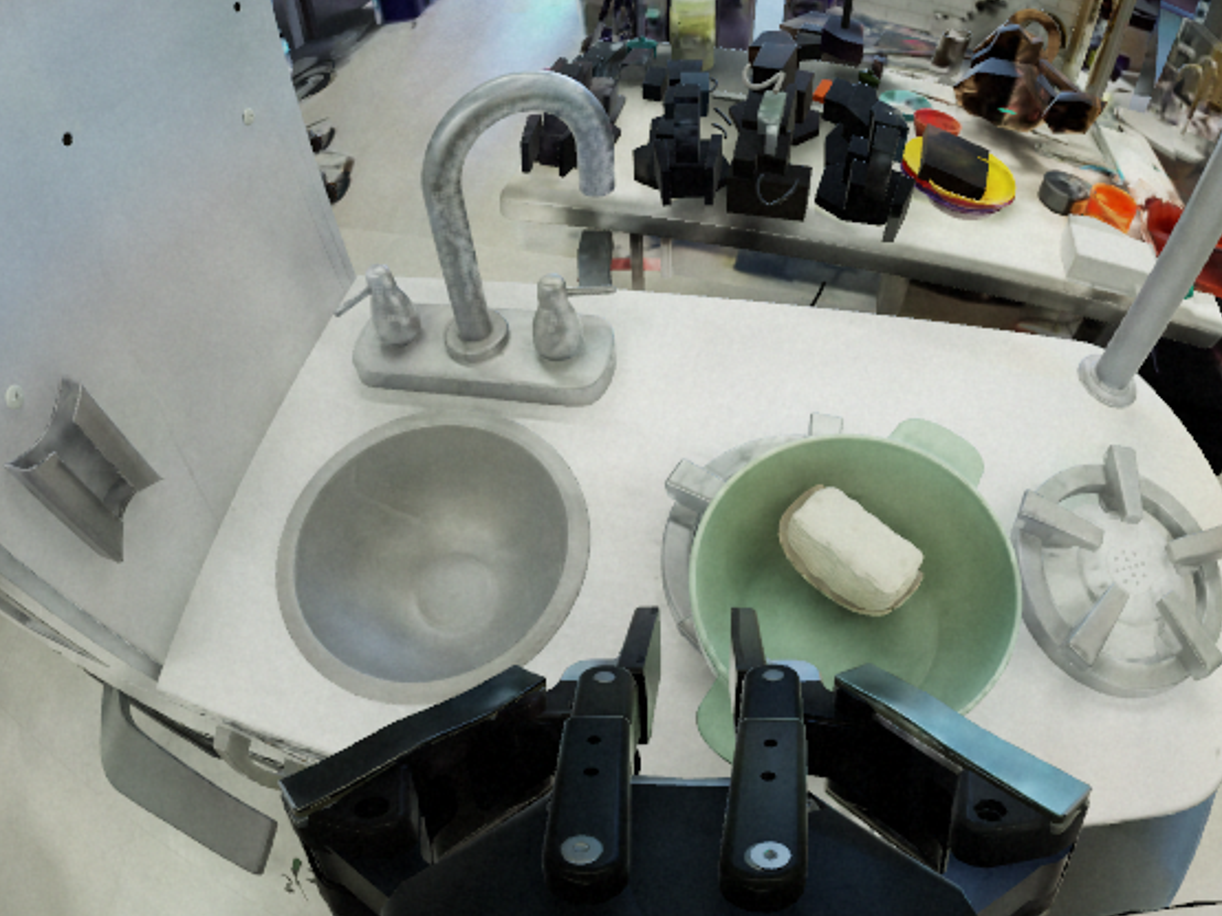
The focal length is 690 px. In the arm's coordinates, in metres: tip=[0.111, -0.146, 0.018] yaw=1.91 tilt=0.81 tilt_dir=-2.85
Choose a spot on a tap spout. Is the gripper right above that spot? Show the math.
Tap spout: pixel (599, 166)
Where the gripper would land: (689, 726)
Offset right in the picture ≈ -0.053 m
Offset up in the picture ≈ 0.236 m
Picture right, in the arm's axes = (cos(yaw), sin(yaw)) = (cos(1.91), sin(1.91)) = (-0.333, 0.943)
Picture up, in the arm's axes = (-sin(yaw), cos(yaw)) = (-0.943, -0.333)
Move = offset right × picture right + offset up × picture up = -0.053 × (-0.333, 0.943) + 0.236 × (-0.943, -0.333) = (-0.205, -0.129) m
Goal = tip + move = (0.111, -0.146) + (-0.205, -0.129) = (-0.094, -0.275) m
Distance to move = √((-0.205)² + (-0.129)²) = 0.242 m
Lined up (within 0.02 m)? 0.242 ≥ 0.02, so no
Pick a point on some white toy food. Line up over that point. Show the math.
White toy food: pixel (815, 544)
Where the gripper would land: (689, 726)
Offset right in the picture ≈ 0.045 m
Offset up in the picture ≈ 0.054 m
Picture right, in the arm's axes = (cos(yaw), sin(yaw)) = (cos(1.91), sin(1.91)) = (-0.333, 0.943)
Picture up, in the arm's axes = (-sin(yaw), cos(yaw)) = (-0.943, -0.333)
Move = offset right × picture right + offset up × picture up = 0.045 × (-0.333, 0.943) + 0.054 × (-0.943, -0.333) = (-0.066, 0.024) m
Goal = tip + move = (0.111, -0.146) + (-0.066, 0.024) = (0.045, -0.122) m
Distance to move = √((-0.066)² + 0.024²) = 0.070 m
Lined up already (within 0.02 m)? 0.070 ≥ 0.02, so no
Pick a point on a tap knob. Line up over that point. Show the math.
Tap knob: pixel (382, 282)
Where the gripper would land: (689, 726)
Offset right in the picture ≈ -0.172 m
Offset up in the picture ≈ 0.198 m
Picture right, in the arm's axes = (cos(yaw), sin(yaw)) = (cos(1.91), sin(1.91)) = (-0.333, 0.943)
Picture up, in the arm's axes = (-sin(yaw), cos(yaw)) = (-0.943, -0.333)
Move = offset right × picture right + offset up × picture up = -0.172 × (-0.333, 0.943) + 0.198 × (-0.943, -0.333) = (-0.129, -0.228) m
Goal = tip + move = (0.111, -0.146) + (-0.129, -0.228) = (-0.018, -0.374) m
Distance to move = √((-0.129)² + (-0.228)²) = 0.262 m
Lined up already (within 0.02 m)? 0.262 ≥ 0.02, so no
